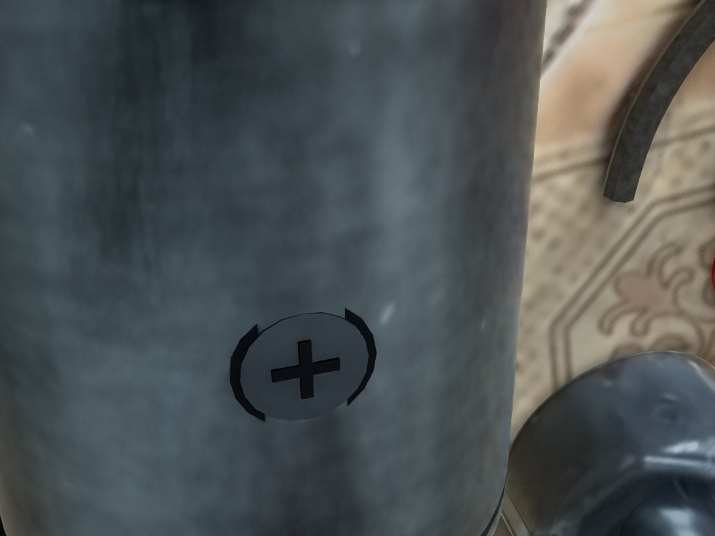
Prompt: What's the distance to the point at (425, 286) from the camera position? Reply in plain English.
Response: About 119 mm.

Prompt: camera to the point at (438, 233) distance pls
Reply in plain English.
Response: About 117 mm from the camera.

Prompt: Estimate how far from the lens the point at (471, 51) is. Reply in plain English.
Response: About 108 mm.

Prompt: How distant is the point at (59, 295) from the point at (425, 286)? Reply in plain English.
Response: Around 41 mm, point to point.

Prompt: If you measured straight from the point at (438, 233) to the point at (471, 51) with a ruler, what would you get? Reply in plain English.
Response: About 21 mm.

